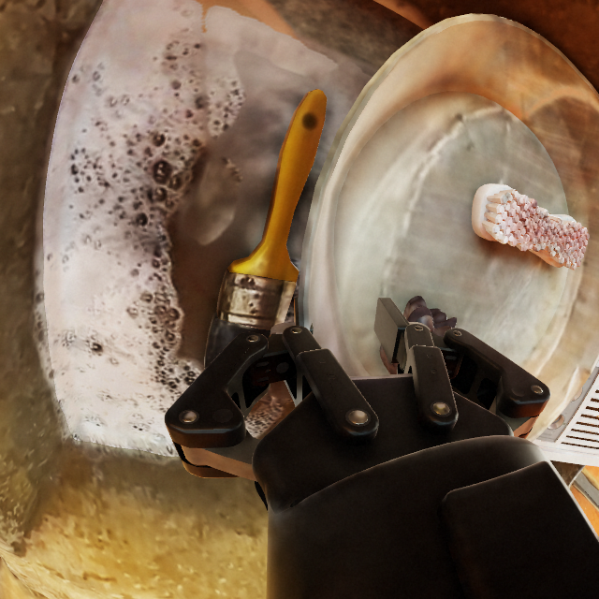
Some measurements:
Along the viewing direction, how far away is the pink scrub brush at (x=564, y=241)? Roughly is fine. 20 cm
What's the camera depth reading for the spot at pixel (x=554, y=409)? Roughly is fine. 24 cm
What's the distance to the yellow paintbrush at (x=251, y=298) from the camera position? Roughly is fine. 21 cm
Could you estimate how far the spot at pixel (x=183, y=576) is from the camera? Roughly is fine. 17 cm
